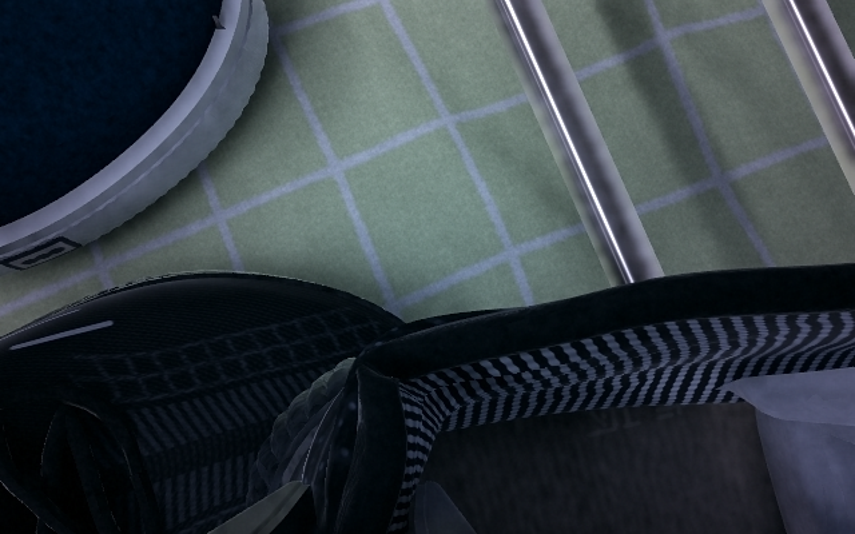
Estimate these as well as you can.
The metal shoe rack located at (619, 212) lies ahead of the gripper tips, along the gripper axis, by 8.4 centimetres.
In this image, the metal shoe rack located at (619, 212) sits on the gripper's right.
